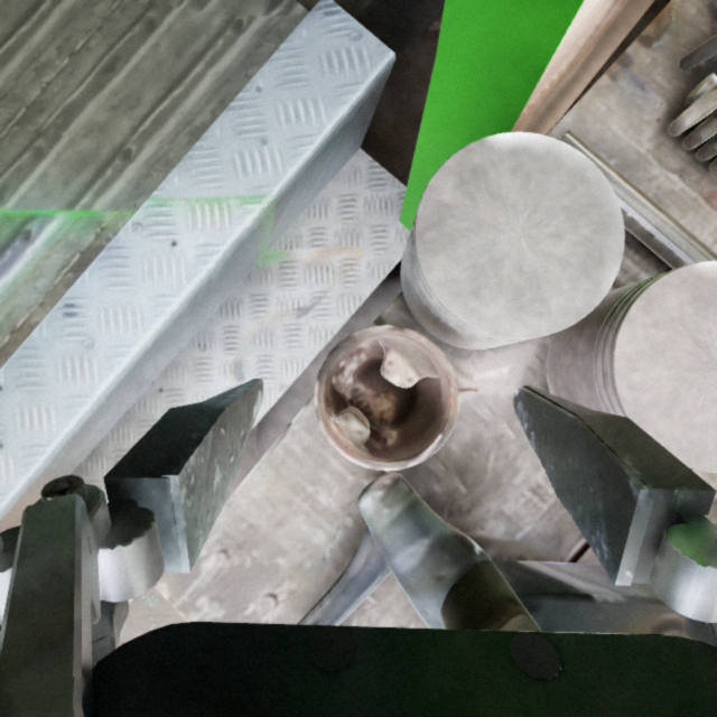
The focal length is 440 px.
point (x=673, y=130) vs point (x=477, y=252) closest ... Point (x=477, y=252)
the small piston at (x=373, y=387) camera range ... 21.4 cm
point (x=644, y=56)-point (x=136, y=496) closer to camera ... Point (x=136, y=496)
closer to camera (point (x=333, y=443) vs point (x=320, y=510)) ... Point (x=333, y=443)
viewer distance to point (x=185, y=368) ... 54.0 cm
